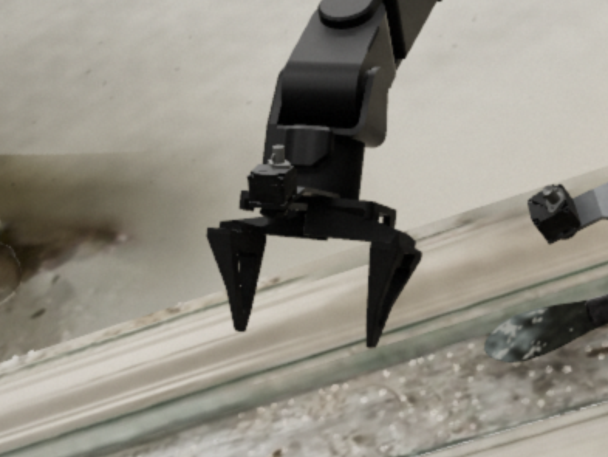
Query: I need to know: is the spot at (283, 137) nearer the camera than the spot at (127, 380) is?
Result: Yes
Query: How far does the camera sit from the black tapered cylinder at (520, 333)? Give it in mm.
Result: 818 millimeters
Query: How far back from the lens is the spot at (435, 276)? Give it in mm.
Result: 920 millimeters
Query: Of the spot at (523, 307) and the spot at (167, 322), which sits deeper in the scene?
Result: The spot at (167, 322)
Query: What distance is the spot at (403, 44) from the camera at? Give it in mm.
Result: 884 millimeters
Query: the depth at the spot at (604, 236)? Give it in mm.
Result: 884 millimeters
